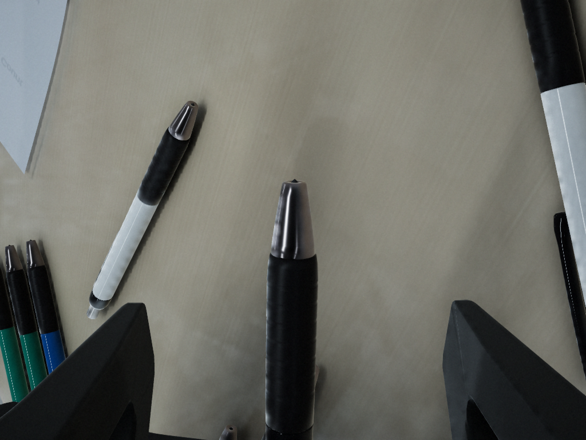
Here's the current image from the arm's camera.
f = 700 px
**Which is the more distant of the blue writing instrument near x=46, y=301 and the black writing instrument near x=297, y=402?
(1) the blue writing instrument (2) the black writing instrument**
1

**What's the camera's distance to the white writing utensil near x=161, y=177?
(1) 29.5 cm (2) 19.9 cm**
1

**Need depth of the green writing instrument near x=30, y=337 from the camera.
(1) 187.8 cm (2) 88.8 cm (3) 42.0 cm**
3

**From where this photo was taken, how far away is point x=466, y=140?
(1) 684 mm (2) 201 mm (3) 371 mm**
2

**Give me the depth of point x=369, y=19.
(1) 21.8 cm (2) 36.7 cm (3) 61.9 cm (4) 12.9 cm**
1

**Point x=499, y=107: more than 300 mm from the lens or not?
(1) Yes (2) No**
2

